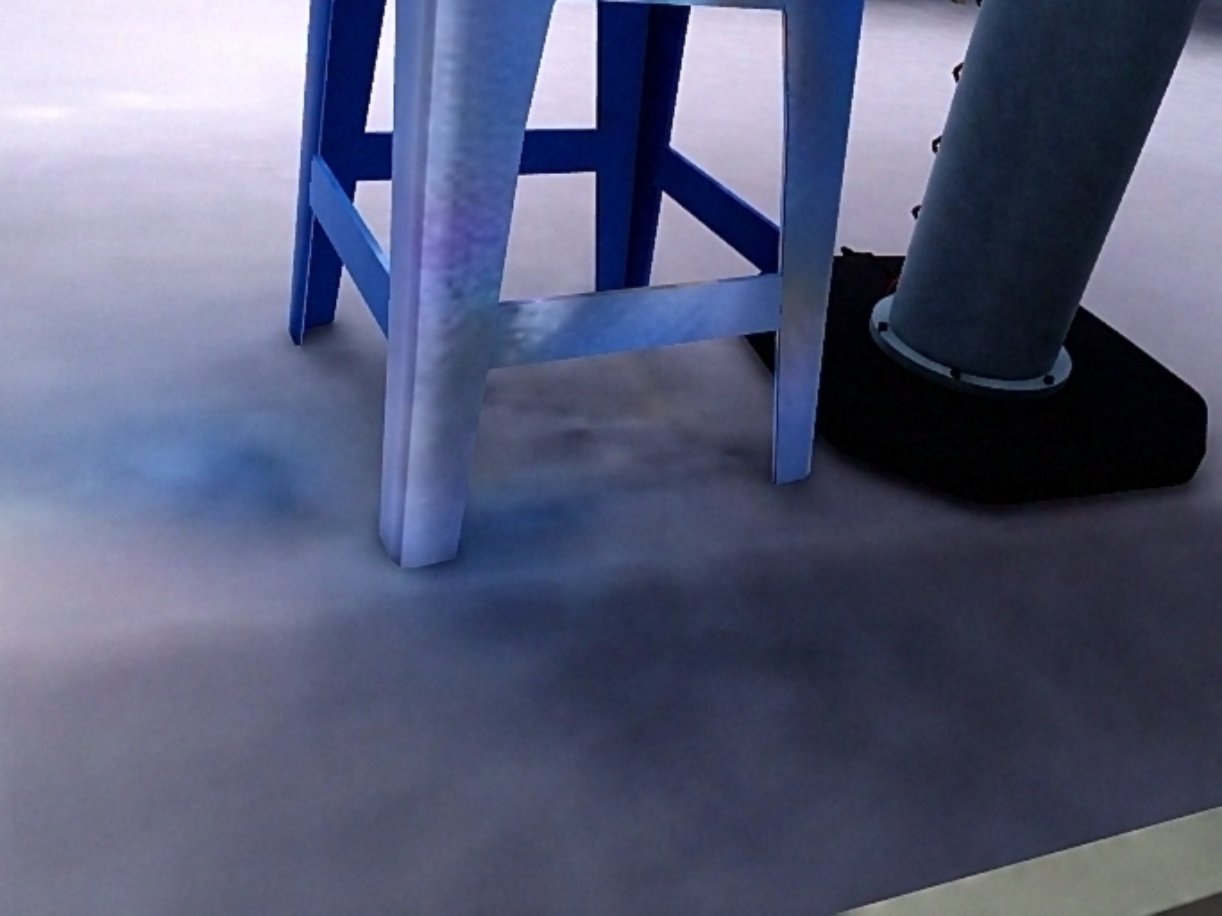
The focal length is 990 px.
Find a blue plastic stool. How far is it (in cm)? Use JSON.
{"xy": [473, 38], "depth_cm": 54.4}
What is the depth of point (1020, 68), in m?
0.84
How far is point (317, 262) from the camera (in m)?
0.91
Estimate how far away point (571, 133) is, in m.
0.95
